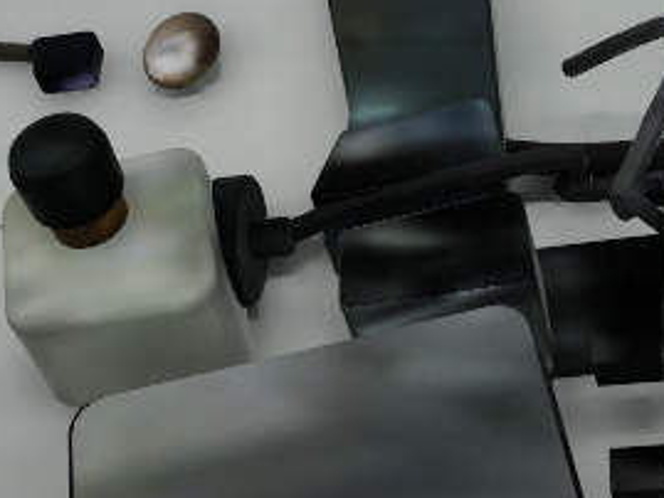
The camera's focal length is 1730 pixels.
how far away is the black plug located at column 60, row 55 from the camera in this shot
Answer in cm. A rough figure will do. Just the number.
71

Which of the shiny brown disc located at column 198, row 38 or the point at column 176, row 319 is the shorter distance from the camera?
point at column 176, row 319

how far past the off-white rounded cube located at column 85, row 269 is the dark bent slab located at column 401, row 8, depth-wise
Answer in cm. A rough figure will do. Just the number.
9

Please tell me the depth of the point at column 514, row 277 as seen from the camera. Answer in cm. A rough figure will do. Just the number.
52

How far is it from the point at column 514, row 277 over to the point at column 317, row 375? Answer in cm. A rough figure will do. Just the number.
7

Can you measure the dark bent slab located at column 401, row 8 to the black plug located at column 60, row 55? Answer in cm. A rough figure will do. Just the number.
14

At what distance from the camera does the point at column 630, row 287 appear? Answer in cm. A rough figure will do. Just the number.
56

